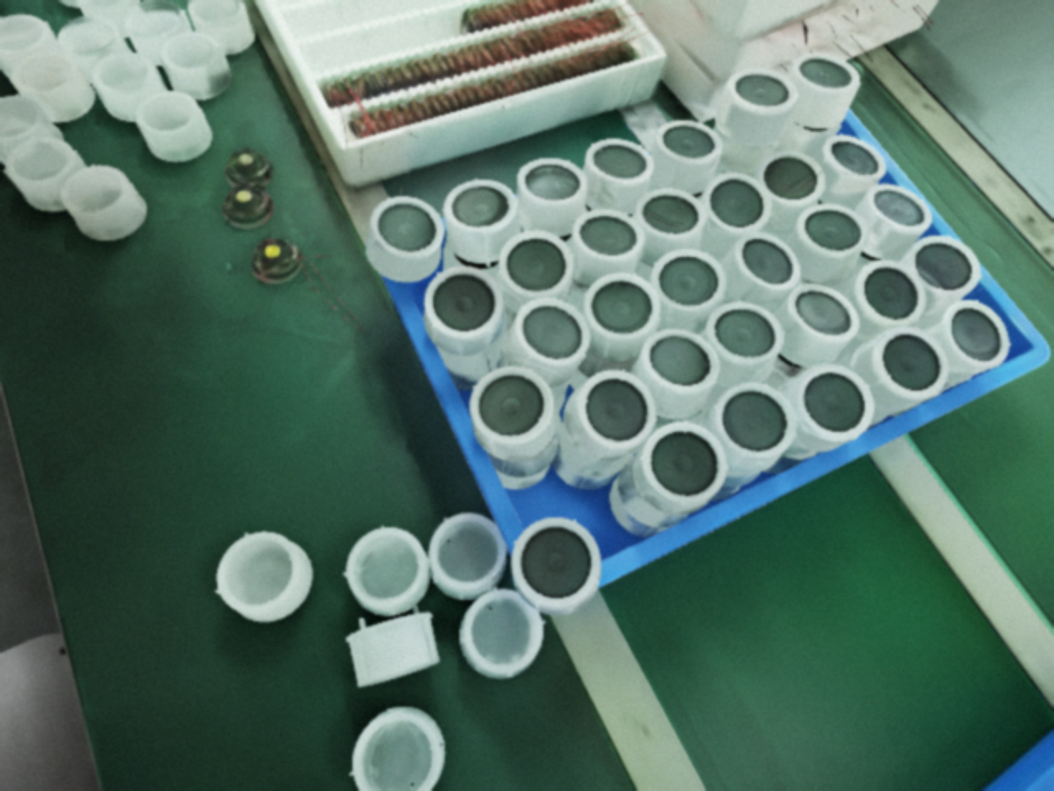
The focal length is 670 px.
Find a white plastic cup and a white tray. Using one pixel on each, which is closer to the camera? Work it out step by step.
White plastic cup: pixel (405, 640), depth ≈ 49.7 cm
White tray: pixel (427, 25), depth ≈ 79.8 cm
Depths: 49.7 < 79.8
Closer to the camera: white plastic cup
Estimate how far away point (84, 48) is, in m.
0.77
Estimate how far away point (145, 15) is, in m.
0.78
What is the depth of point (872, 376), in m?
0.56
